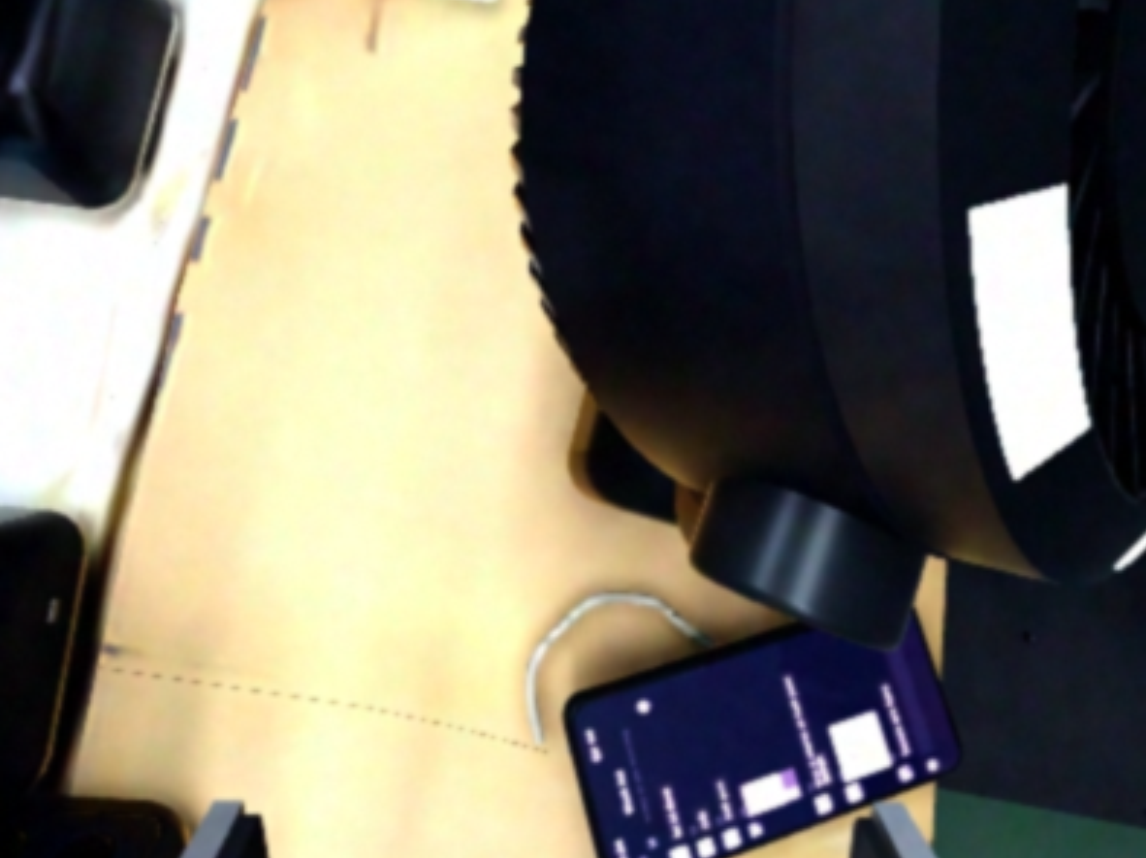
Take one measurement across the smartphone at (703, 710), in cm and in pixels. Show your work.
Physical size ≈ 16.2 cm
Opposite edges: (573, 760), (921, 628)
Apparent size = √((921 − 573)² + (760 − 628)²) = 372 px
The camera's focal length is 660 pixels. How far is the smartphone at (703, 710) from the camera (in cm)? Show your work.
Distance = focal length × physical size / apparent size = 660 × 16.2 / 372 = 28.7 cm
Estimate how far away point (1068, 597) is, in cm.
67.5
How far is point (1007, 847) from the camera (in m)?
0.971
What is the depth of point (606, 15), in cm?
10.5
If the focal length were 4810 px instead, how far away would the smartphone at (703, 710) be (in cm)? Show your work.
Distance = focal length × physical size / apparent size = 4810 × 16.2 / 372 = 209.5 cm
